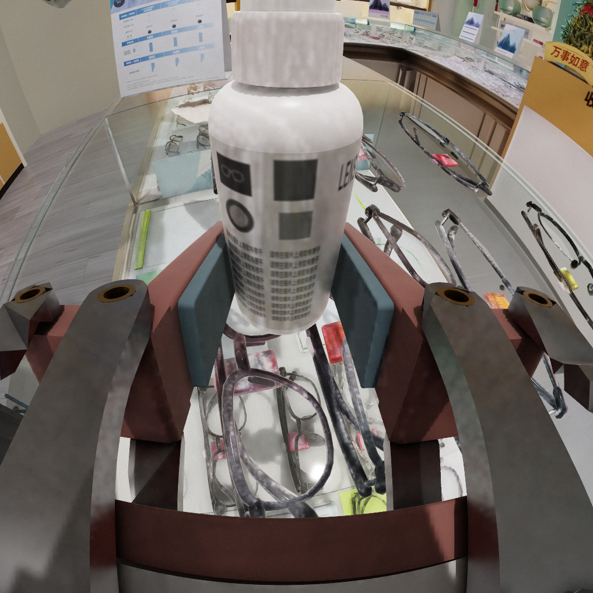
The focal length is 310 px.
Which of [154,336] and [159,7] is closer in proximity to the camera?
[154,336]

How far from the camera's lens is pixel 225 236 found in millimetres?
78

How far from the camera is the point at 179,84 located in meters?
0.44

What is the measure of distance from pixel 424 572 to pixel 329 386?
4.92 inches

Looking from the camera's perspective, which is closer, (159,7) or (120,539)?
(120,539)

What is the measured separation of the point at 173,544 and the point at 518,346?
5.1 centimetres

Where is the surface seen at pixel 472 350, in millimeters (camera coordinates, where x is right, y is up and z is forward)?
(19, -6, 30)

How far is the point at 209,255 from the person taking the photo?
0.234 feet

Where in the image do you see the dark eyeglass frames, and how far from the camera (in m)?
[445, 241], 0.187 m

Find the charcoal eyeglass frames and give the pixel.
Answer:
(444,164)

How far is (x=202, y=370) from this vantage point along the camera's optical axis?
0.184 ft

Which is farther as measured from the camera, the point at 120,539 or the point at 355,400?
the point at 355,400

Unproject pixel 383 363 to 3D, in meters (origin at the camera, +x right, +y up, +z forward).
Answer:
(0.016, -0.012, 0.056)

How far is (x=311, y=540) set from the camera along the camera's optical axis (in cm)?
1.7

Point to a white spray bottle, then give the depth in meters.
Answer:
[294,182], 0.055 meters

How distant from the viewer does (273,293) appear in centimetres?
8.3

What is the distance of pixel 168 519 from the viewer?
0.056 feet

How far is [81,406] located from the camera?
0.02 meters

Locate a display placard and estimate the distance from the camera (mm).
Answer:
(158,38), 379 mm

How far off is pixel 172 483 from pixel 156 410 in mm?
12
